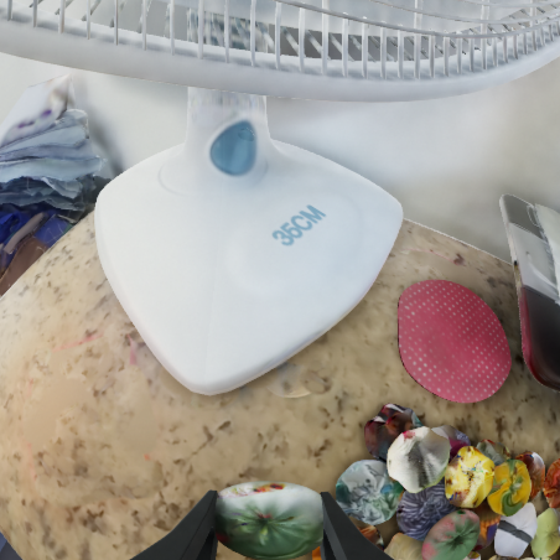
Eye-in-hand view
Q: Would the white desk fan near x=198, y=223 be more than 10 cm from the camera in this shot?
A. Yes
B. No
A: A.
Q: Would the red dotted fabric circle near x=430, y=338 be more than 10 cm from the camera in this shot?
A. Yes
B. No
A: A.
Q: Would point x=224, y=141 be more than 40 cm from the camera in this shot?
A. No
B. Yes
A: A.
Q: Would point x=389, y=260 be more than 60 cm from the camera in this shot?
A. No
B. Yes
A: A.
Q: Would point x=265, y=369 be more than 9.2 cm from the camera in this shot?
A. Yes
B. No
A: A.
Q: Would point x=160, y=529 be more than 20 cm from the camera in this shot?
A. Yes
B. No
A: B.
